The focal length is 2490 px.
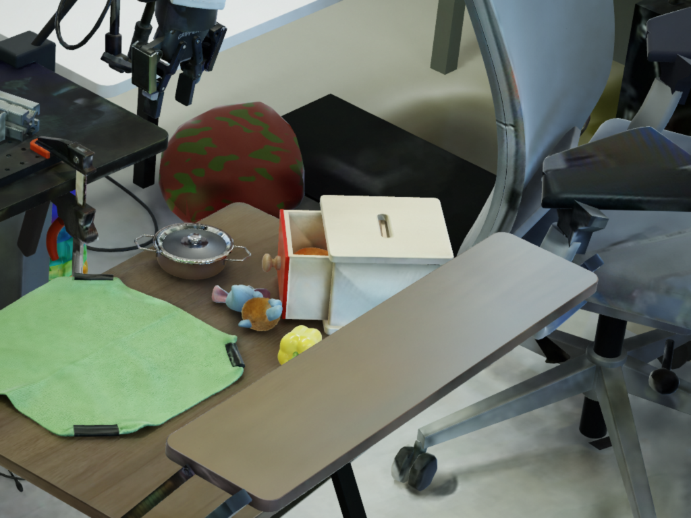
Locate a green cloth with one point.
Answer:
(142,346)

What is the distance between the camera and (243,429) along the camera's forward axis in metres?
2.608

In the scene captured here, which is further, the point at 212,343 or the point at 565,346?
the point at 565,346

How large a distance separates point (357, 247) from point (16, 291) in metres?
1.107

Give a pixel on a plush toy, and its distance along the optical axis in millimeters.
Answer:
[256,299], 3011 millimeters

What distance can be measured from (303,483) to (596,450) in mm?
1602

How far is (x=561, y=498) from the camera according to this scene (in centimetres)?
395.8

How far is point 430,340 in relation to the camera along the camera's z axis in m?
2.793

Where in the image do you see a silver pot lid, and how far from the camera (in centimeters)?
[175, 240], 311.1 centimeters

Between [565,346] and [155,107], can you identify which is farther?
[565,346]

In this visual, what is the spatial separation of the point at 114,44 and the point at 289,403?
2.807 ft

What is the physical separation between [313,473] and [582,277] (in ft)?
1.764

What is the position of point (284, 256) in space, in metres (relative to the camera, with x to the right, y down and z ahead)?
(-0.073, -0.003, 2.994)

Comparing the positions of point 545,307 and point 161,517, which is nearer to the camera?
point 161,517

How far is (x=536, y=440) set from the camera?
4.088 meters

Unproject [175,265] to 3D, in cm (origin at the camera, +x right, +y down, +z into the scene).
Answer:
(-21.1, 0.8, 308.2)

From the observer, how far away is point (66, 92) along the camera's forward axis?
3.328 m

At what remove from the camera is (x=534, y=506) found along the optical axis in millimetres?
3933

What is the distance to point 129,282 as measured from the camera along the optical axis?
3076 millimetres

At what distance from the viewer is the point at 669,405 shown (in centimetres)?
400.1
